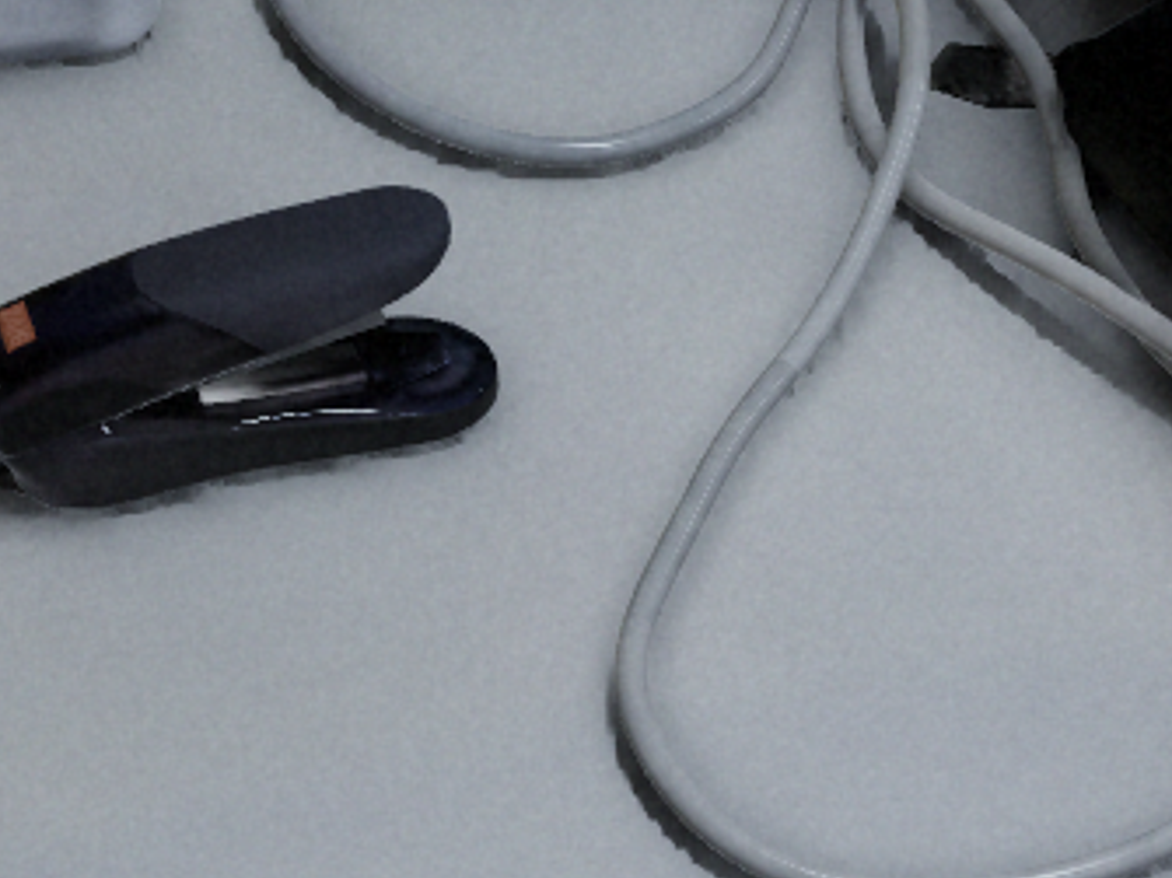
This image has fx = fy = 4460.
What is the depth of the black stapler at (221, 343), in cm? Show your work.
Actual span ≈ 6.2 cm
Opposite edges: (195, 231), (251, 471)
Span in the image = √((251 − 195)² + (471 − 231)²) = 246 px
Distance = focal length × actual span ÷ span in the image = 4460 × 6.2 ÷ 246 = 112.4 cm
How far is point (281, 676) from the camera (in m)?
1.085
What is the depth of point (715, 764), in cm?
107.0
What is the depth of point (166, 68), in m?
1.233
